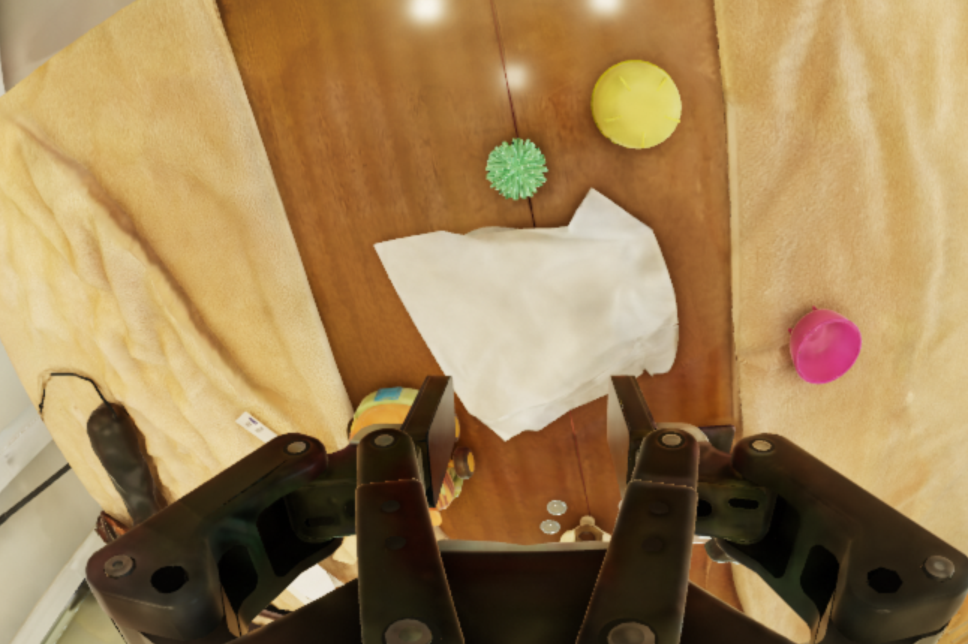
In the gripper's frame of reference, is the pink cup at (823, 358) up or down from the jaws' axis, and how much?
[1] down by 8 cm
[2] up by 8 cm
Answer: [1]
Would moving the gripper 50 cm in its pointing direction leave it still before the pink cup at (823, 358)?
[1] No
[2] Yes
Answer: [1]
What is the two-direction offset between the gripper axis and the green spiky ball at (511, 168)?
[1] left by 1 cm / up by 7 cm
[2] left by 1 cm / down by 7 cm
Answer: [1]
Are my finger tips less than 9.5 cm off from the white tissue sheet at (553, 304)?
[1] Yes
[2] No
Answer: [2]
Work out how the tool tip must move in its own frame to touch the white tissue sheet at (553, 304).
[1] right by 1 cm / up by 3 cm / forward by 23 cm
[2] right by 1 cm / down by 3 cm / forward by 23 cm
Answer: [2]
